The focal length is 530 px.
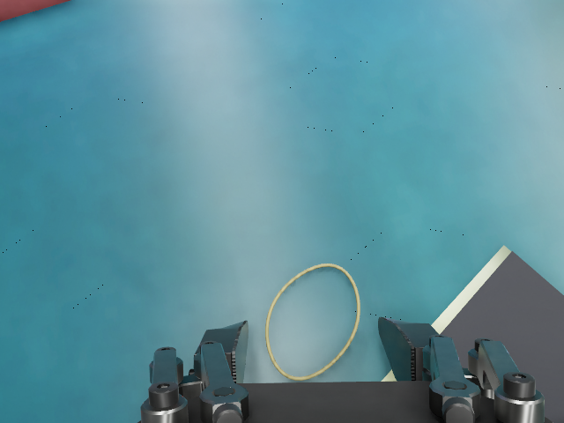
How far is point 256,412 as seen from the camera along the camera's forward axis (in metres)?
0.12

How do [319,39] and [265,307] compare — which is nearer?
[265,307]

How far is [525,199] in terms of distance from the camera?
257 mm

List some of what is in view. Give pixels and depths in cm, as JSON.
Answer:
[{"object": "pale yellow rubber band", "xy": [358, 313], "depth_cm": 23.7}]

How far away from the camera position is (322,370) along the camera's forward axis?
0.752ft

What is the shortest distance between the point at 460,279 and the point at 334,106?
0.11 m

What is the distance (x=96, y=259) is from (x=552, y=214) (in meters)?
0.22

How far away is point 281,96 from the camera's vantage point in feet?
0.92

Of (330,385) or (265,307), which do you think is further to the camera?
(265,307)

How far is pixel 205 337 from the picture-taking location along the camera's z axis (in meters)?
0.19

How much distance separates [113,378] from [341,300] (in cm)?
10.7

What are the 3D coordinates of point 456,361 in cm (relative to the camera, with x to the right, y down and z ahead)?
(4.4, 3.8, 13.3)

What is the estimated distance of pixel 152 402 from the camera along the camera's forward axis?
0.368ft

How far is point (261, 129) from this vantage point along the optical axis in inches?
10.78

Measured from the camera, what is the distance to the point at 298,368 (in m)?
0.23

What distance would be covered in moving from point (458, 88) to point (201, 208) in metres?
0.15

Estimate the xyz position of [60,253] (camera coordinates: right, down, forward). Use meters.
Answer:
(-0.106, 0.020, 0.253)

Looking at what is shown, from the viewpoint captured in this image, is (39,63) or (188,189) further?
(39,63)
